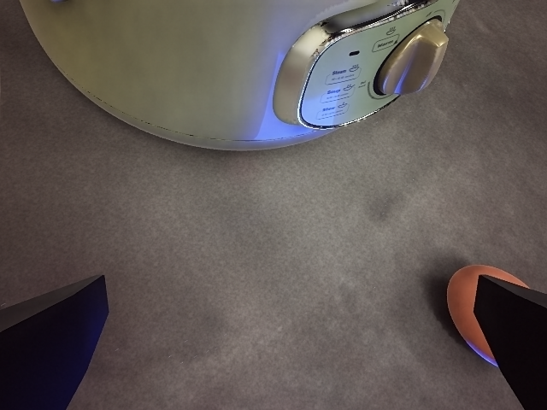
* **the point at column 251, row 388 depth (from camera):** 21.8 centimetres
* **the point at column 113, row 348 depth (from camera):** 21.5 centimetres
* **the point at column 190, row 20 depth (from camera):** 16.2 centimetres
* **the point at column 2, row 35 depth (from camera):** 27.7 centimetres
